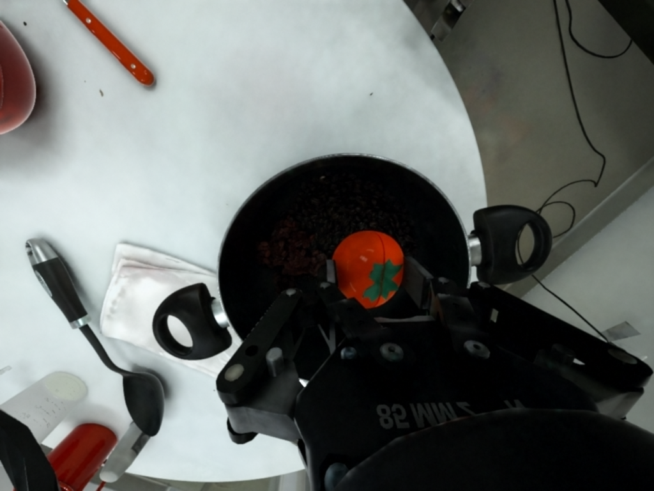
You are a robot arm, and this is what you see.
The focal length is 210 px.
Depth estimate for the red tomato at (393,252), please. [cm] 14.6 centimetres
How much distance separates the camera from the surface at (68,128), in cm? 24.7 centimetres
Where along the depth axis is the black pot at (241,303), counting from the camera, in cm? 23.9 centimetres
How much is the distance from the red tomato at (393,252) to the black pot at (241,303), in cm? 18.1 centimetres
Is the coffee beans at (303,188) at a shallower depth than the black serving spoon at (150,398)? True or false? true
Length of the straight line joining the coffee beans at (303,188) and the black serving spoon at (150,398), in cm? 44.3 centimetres
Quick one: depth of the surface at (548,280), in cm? 104.6 centimetres
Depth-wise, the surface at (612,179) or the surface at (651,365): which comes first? the surface at (651,365)
